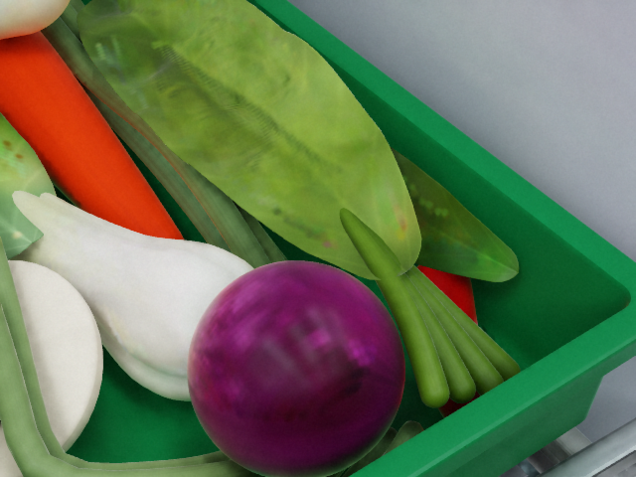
**Question:** Could you figure out which of the purple onion at 300,395 and the long green leafy vegetable at 367,195 is farther away?
1. the long green leafy vegetable 2. the purple onion
**Answer:** 1

**Question:** Is the point at 499,387 or the point at 452,175 the nearer one?
1. the point at 452,175 2. the point at 499,387
**Answer:** 2

**Question:** Work out how far the point at 548,393 is from the camera's viewpoint.
1. 16 inches 2. 8 inches
**Answer:** 1

**Question:** Would you say the point at 356,294 sits under 8.1 inches away from the camera?
1. Yes 2. No
**Answer:** 2

**Question:** How much distance separates the camera from the point at 142,349?
1. 9 inches 2. 4 inches 3. 17 inches 4. 34 inches
**Answer:** 3

**Question:** Camera-to-point at 70,66 range?
1. 14 inches 2. 22 inches 3. 6 inches 4. 9 inches
**Answer:** 2

